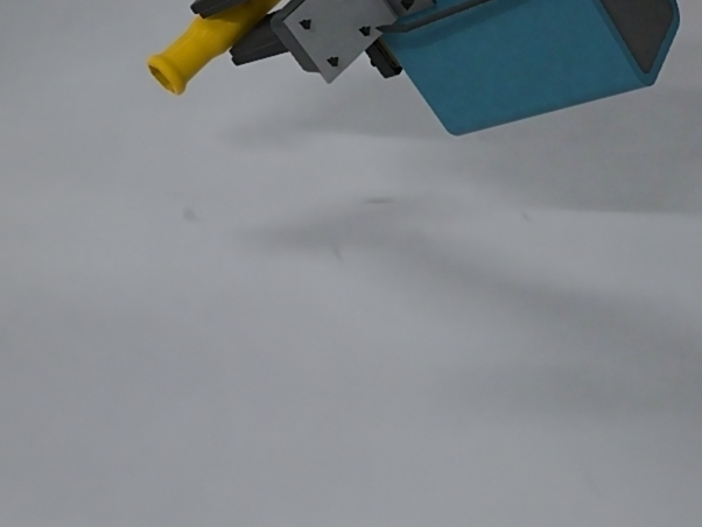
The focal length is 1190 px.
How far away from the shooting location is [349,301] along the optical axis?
1.606ft

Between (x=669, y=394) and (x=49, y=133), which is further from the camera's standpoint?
(x=49, y=133)

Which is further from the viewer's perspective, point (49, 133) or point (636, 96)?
point (636, 96)

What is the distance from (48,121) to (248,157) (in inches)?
3.67

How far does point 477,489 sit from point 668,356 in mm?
112

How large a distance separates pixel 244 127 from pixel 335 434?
0.182 m

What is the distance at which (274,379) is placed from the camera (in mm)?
456

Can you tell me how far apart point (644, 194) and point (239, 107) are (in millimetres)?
198

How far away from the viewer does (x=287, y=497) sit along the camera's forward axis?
419mm

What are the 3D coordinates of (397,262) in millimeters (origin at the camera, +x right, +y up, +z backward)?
(20, 0, -509)

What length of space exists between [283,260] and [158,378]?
0.267ft

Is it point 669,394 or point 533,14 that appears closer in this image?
point 533,14

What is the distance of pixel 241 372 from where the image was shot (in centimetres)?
45.6

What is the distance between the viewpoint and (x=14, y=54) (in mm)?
583

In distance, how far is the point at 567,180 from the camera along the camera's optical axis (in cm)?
56.4

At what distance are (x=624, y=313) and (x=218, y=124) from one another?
207 mm

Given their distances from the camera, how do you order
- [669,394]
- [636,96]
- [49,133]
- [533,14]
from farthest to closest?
[636,96], [49,133], [669,394], [533,14]

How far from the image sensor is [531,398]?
46.4 centimetres

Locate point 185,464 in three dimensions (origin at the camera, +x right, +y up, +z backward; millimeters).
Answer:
(-58, -71, -424)

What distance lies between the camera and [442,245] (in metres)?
0.520

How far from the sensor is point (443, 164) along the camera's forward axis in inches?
22.07

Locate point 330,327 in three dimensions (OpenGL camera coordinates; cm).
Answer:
(-0.8, -2.5, -47.8)

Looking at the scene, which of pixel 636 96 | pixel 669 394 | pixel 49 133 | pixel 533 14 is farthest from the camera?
pixel 636 96
